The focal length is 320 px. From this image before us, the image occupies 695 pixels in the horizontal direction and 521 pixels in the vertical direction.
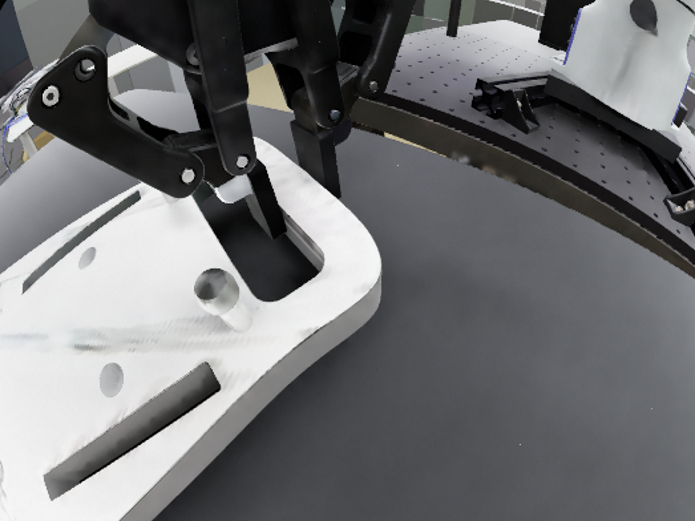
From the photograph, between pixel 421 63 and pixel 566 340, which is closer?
pixel 566 340

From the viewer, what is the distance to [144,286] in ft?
0.348

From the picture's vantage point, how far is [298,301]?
9.9 cm

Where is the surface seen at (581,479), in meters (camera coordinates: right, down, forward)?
(0.096, 0.094, 0.084)

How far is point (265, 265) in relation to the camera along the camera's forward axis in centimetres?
15.5

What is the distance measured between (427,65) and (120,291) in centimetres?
39.0

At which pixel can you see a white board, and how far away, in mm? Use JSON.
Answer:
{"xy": [168, 283], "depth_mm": 106}

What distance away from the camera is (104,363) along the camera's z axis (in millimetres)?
87

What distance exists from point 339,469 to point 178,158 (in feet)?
0.380

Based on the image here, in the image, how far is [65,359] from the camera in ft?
0.288

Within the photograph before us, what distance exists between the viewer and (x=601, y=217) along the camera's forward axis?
0.206m

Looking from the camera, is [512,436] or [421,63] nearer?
[512,436]

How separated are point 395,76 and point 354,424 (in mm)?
328

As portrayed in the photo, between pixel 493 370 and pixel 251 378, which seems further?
pixel 493 370

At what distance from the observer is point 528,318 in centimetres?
13.3

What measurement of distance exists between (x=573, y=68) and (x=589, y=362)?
0.300m

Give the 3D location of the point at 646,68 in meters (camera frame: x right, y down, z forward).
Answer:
(0.279, -0.179, 0.157)

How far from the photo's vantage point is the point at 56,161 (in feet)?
0.815
